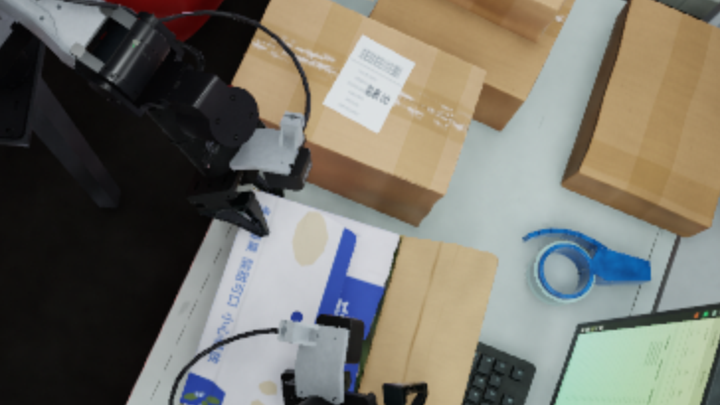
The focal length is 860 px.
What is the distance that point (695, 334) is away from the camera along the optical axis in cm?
81.7

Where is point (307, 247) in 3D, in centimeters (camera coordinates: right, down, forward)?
(-5.9, 5.1, 96.5)

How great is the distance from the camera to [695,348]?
2.645 ft

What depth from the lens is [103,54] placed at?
2.571 feet

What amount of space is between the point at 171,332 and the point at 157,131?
91.7 centimetres

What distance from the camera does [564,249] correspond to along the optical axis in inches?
45.71

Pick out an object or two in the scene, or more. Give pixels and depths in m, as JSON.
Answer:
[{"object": "black computer monitor", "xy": [610, 398], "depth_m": 0.919}, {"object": "brown parcel box", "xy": [685, 93], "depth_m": 1.181}, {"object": "blue tape dispenser", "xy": [624, 269], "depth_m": 1.151}]

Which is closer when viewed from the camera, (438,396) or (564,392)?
(438,396)

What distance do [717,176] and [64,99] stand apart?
4.612ft

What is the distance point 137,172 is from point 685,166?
47.36 inches

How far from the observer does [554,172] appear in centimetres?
121.7

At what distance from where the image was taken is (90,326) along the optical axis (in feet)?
5.991

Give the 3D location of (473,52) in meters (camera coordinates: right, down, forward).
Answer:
(0.146, -0.194, 1.111)

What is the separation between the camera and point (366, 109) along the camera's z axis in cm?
101.2

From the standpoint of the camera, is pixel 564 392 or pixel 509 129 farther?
pixel 509 129

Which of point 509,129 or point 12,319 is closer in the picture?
point 509,129

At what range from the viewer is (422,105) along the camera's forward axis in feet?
3.345

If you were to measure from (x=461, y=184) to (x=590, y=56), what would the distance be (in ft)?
0.916
